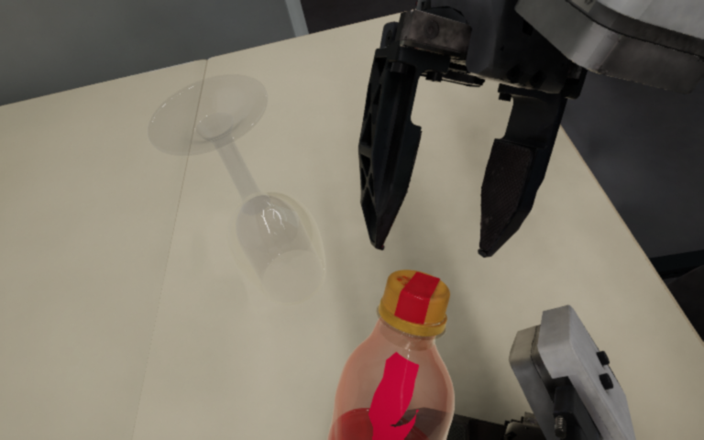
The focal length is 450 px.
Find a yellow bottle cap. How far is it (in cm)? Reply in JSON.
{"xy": [420, 299], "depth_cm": 18.8}
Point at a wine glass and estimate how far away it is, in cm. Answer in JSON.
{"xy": [278, 244], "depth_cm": 30.8}
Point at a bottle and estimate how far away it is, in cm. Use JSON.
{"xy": [371, 395], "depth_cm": 19.3}
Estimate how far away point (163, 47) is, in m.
0.726
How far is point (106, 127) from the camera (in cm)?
58.5
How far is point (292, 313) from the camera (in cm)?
36.1
